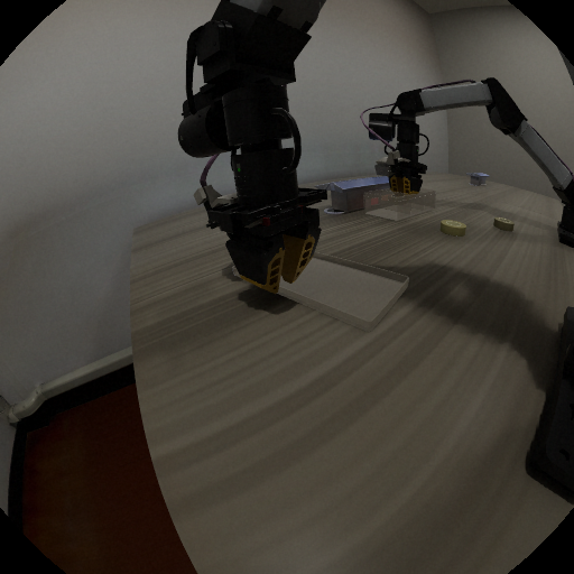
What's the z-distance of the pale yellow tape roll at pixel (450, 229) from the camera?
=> about 39.3 centimetres
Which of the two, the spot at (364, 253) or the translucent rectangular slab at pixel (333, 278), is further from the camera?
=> the spot at (364, 253)
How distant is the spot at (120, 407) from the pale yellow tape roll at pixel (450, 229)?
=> about 145.2 centimetres
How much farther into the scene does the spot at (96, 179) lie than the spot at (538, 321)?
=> about 54.1 centimetres
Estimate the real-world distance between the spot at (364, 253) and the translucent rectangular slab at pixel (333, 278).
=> about 9.4 centimetres
